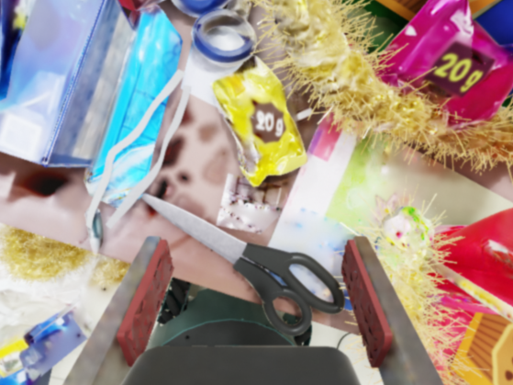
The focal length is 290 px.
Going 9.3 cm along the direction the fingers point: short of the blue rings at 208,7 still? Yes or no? yes
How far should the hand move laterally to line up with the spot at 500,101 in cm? 14.2 cm right
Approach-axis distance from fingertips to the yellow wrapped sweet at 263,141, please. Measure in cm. 10.6 cm
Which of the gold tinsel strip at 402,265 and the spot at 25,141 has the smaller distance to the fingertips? the gold tinsel strip at 402,265
